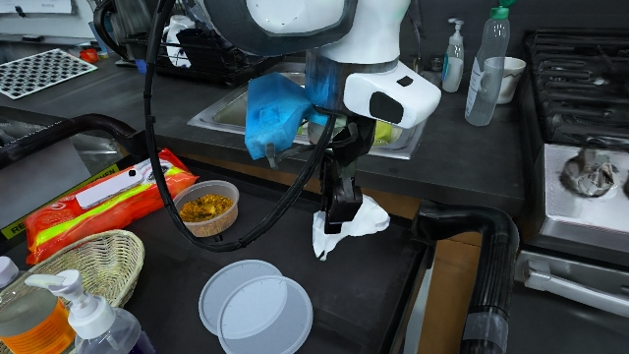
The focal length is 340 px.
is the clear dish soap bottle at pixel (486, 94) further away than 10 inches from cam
Yes.
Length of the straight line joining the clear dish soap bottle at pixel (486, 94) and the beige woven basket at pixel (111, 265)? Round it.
29 inches.
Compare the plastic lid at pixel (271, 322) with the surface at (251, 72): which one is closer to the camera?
The plastic lid at pixel (271, 322).
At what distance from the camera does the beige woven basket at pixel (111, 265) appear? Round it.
20 inches.
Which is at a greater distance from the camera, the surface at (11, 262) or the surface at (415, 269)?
The surface at (415, 269).
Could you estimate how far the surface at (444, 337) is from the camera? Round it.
34 inches.
